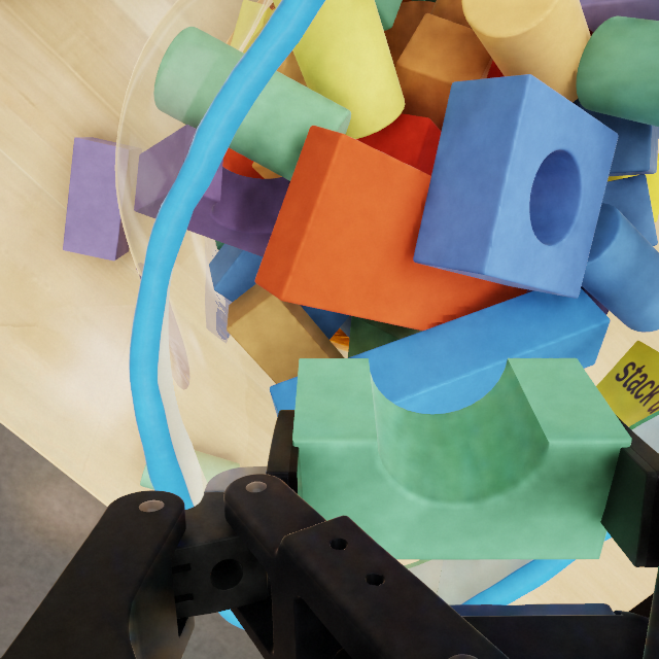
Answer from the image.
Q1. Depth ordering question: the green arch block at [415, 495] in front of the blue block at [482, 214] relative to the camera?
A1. Yes.

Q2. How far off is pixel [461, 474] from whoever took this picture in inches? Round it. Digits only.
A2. 6

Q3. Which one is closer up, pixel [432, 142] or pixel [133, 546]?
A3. pixel [133, 546]

